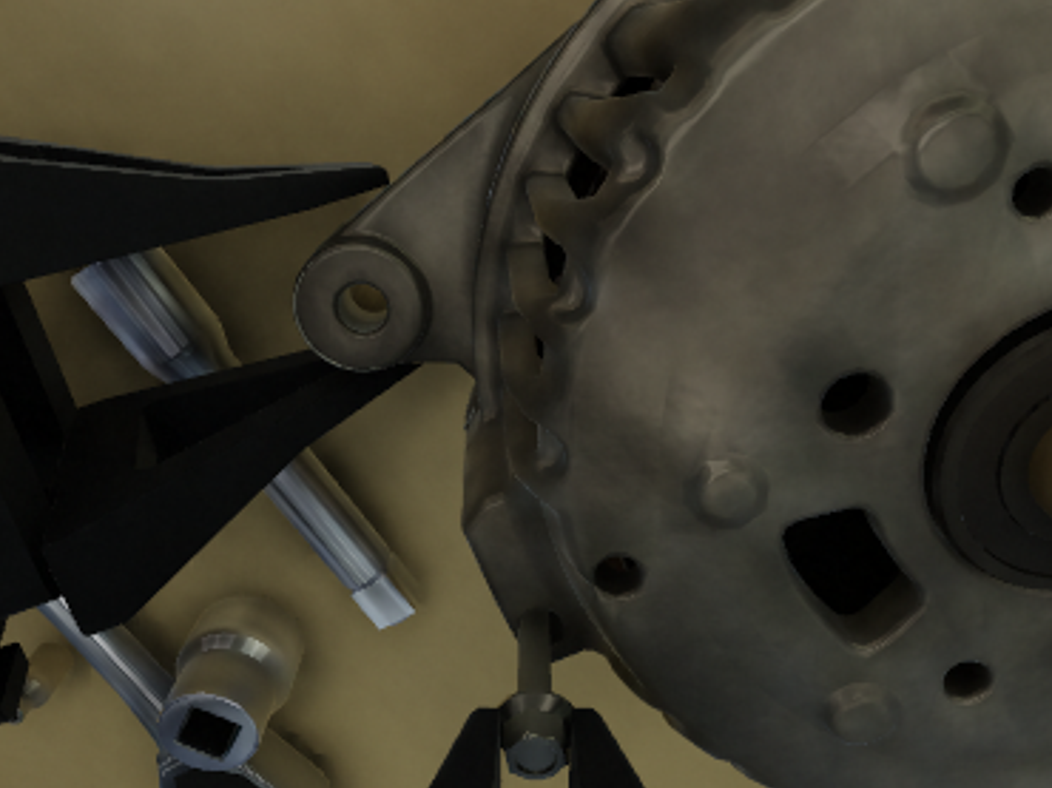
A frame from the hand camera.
1. The silver socket at 208,701: how wide?
32 mm
2. How do the silver socket at 208,701 and the through bolt compare, which is closer to the camera?
the through bolt
3. Between the through bolt at 524,723 and the silver socket at 208,701, how far is it?
153 mm
